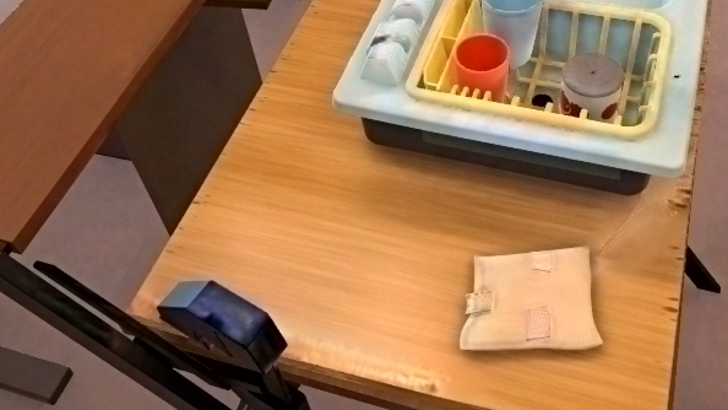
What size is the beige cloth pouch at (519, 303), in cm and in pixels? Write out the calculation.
Real size ≈ 8.8 cm
Edge pixels: (466, 308), (590, 297)
Size in the image = √((590 − 466)² + (308 − 297)²) = 124 px
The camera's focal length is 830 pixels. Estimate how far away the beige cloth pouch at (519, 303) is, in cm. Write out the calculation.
Depth = focal length × real size / size in the image = 830 × 8.8 / 124 = 58.9 cm
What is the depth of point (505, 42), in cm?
63.6
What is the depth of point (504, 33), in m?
0.653
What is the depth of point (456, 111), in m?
0.617
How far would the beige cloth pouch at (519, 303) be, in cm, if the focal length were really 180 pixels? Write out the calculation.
Depth = focal length × real size / size in the image = 180 × 8.8 / 124 = 12.8 cm
